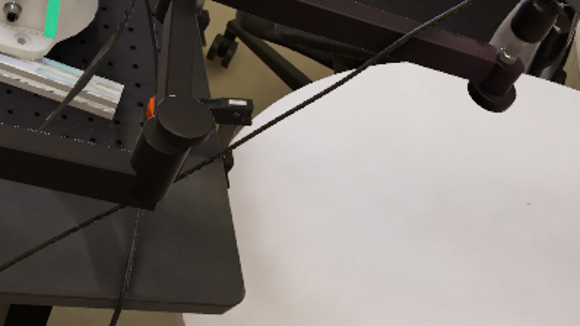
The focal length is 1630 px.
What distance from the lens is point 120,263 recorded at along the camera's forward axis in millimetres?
1440

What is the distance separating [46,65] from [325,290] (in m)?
0.493

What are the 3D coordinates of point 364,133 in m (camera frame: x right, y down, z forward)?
(0.093, -0.037, 2.048)

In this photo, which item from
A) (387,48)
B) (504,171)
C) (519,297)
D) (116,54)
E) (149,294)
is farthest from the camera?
(504,171)

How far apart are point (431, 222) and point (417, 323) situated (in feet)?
0.529

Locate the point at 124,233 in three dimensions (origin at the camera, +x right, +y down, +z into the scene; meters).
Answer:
(-0.148, 0.063, 1.465)

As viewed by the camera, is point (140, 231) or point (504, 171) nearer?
point (140, 231)

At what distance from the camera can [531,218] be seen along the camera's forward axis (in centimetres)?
204.3

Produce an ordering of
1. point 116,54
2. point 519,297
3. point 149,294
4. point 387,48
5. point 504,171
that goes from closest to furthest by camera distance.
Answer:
point 387,48, point 149,294, point 116,54, point 519,297, point 504,171

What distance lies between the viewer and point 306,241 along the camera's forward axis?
74.68 inches

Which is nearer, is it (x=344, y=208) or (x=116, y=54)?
(x=116, y=54)

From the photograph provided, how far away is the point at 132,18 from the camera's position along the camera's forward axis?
5.360ft

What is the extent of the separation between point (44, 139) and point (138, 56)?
0.548 m

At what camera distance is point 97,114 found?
1.530m

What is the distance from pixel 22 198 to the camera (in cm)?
145.4

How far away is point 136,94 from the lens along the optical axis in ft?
5.137

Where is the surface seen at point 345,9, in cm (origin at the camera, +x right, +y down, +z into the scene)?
(3.9, -10.8, 115.2)

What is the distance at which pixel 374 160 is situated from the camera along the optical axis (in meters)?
2.023

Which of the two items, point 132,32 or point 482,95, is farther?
point 132,32

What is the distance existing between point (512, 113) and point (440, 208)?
22.9 centimetres

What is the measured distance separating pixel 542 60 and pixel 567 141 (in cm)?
27.6

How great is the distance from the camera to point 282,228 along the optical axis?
1.899 meters

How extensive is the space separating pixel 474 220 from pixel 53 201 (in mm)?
702
